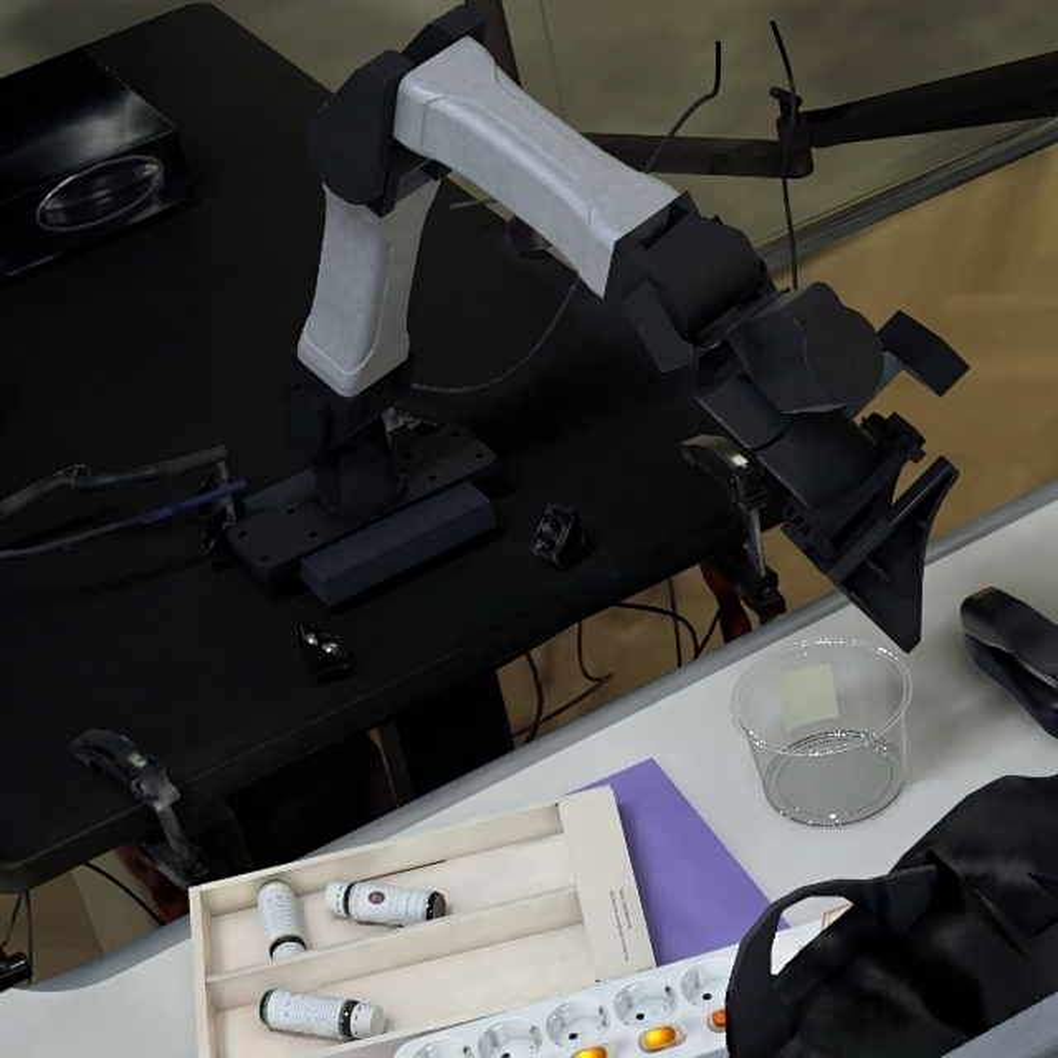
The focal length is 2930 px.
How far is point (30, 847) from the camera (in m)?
1.964
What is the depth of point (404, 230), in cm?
192.4
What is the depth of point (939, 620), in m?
2.048
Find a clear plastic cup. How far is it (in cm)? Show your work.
Location: (817, 700)
Edge pixels: (820, 638), (820, 826)
Size in the image = 826 - 638 = 188 px
Actual size ≈ 12.7 cm
Distance = focal length × actual size / size in the image = 2930 × 12.7 / 188 = 197.9 cm
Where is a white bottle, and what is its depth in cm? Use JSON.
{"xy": [275, 895], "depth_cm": 190.7}
